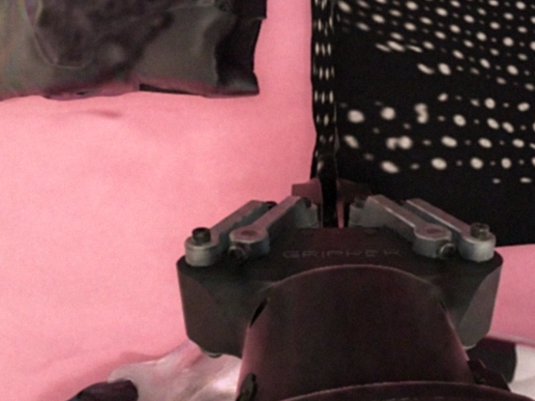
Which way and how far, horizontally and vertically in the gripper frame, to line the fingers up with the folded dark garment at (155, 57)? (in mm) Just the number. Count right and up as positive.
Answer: -105, 65
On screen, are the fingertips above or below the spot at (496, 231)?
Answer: above
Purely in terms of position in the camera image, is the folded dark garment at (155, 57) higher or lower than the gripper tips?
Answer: higher
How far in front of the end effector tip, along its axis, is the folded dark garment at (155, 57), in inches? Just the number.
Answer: 2.0
